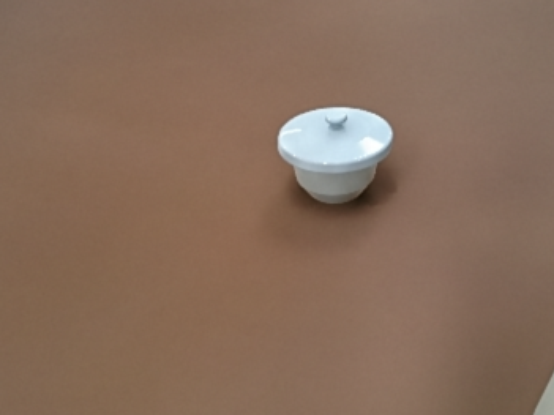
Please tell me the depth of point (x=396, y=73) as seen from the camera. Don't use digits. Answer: seven hundred fifteen millimetres
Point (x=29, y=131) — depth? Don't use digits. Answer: six hundred seventy-six millimetres
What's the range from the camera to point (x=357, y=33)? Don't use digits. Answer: seven hundred fifty-eight millimetres
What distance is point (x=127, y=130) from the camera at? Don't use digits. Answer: six hundred seventy-four millimetres
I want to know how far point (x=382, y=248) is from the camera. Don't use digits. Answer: five hundred seventy-eight millimetres
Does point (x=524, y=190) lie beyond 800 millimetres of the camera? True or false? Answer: false
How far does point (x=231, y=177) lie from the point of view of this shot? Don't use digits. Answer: six hundred thirty-two millimetres
